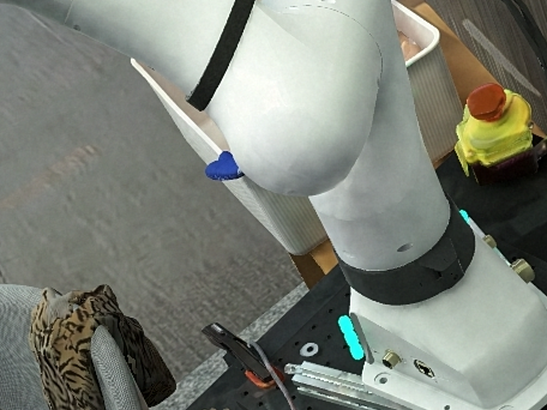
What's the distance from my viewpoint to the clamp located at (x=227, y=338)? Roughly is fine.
1.4 meters
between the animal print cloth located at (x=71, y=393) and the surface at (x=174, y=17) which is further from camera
the animal print cloth located at (x=71, y=393)
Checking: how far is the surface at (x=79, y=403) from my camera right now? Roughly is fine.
1.6 meters
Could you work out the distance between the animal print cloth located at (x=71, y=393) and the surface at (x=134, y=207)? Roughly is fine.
1.5 meters
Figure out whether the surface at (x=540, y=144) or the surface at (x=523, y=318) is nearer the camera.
the surface at (x=523, y=318)
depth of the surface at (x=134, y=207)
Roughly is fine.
3.0 meters
